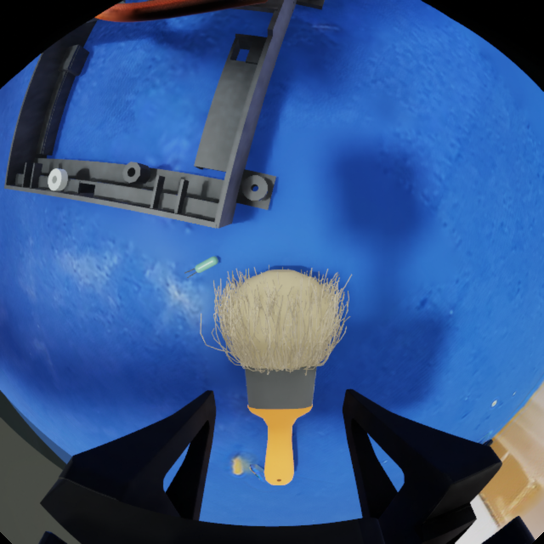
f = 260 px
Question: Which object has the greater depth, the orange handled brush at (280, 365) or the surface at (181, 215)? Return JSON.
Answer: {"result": "orange handled brush at (280, 365)"}

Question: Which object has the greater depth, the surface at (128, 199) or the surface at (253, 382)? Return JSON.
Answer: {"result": "surface at (253, 382)"}

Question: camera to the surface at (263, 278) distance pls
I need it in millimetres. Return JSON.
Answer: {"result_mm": 105}

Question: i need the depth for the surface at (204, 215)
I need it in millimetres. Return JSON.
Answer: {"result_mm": 90}

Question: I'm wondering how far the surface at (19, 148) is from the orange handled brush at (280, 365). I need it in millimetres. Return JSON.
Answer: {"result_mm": 176}

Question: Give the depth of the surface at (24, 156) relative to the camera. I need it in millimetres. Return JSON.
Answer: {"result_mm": 84}

